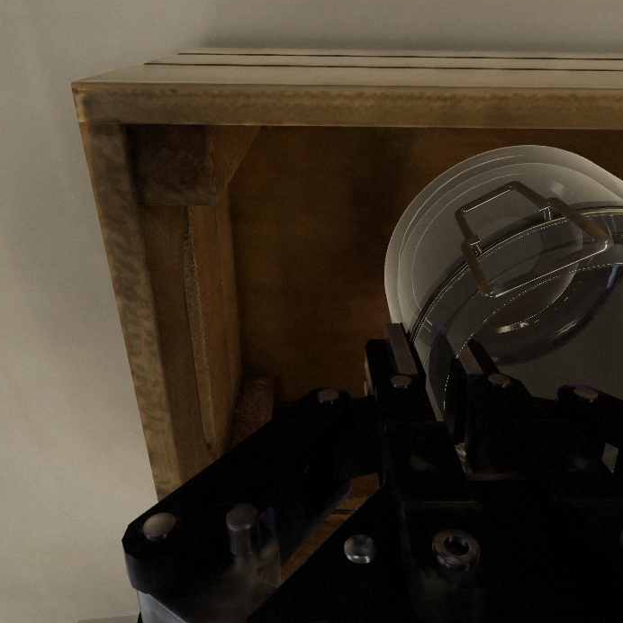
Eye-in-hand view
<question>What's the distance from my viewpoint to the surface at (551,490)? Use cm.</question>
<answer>8 centimetres.</answer>
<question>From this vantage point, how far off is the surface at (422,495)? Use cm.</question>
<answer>8 centimetres.</answer>
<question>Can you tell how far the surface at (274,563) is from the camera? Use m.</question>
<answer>0.09 metres.</answer>
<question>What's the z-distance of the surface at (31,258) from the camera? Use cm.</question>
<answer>30 centimetres.</answer>
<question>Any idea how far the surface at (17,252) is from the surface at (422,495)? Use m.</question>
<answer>0.29 metres.</answer>
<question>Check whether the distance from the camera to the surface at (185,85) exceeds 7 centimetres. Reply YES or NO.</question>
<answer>YES.</answer>
